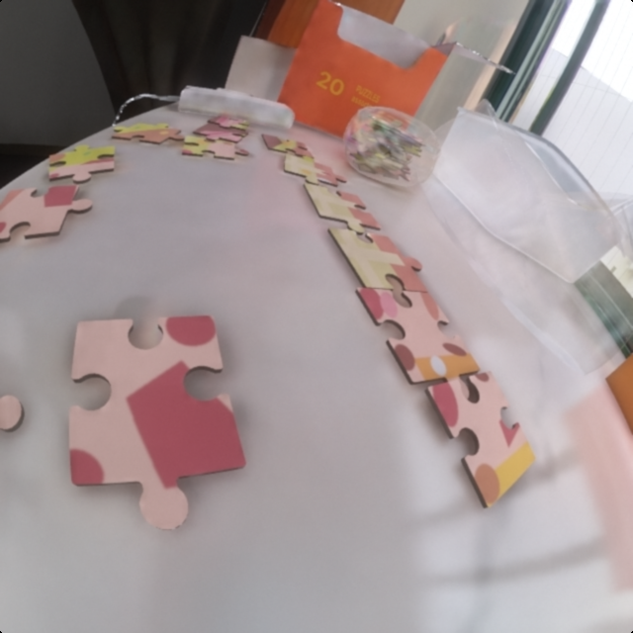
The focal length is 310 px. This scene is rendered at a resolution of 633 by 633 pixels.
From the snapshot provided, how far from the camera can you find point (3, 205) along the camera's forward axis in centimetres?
9.1

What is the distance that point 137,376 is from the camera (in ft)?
0.244

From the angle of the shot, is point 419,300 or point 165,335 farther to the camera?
point 419,300

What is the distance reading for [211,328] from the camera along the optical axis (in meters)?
0.095

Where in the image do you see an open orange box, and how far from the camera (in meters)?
(319, 89), 0.358 meters

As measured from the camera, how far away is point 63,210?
4.16 inches

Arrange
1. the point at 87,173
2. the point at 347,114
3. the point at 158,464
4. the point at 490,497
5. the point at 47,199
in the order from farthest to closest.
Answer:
the point at 347,114 > the point at 87,173 > the point at 47,199 > the point at 490,497 > the point at 158,464

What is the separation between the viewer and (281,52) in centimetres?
44.4

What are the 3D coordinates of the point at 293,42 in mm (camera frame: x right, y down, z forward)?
(-62, -728, 584)

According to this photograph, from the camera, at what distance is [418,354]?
123mm

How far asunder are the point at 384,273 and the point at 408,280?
16 millimetres

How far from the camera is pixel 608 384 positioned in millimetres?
199

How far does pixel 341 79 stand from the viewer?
0.345 metres

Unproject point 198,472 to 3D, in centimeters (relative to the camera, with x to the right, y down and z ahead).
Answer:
(-2.9, 3.8, 6.4)

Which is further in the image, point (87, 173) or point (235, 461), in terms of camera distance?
point (87, 173)

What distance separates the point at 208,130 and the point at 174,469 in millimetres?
293

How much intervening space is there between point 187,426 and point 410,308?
114mm

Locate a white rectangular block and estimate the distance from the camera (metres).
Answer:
(189, 97), 0.270 metres

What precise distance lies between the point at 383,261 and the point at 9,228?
0.194 metres
